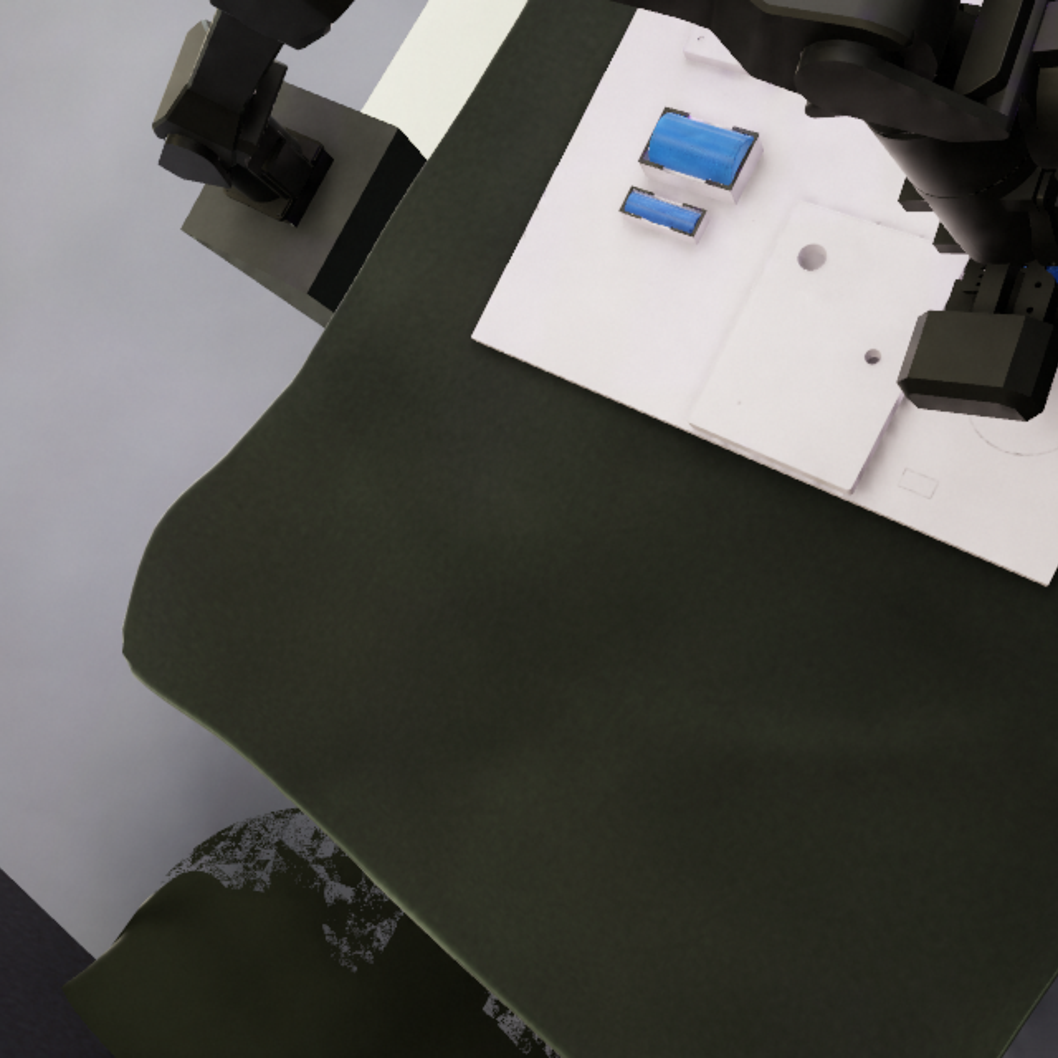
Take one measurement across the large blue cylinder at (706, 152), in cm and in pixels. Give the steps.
Real span ≈ 6.0 cm
Opposite edges: (651, 136), (740, 162)
Span in pixels = sqrt((740 - 651)^2 + (162 - 136)^2) = 93 px
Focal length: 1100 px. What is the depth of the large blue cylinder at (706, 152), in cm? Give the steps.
Depth = focal length * real span / span in pixels = 1100 * 6.0 / 93 = 71.0 cm
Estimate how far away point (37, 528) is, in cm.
185.6
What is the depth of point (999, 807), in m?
0.58
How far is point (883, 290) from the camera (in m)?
0.63
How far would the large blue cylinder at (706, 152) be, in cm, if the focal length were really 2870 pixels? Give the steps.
Depth = focal length * real span / span in pixels = 2870 * 6.0 / 93 = 185.2 cm
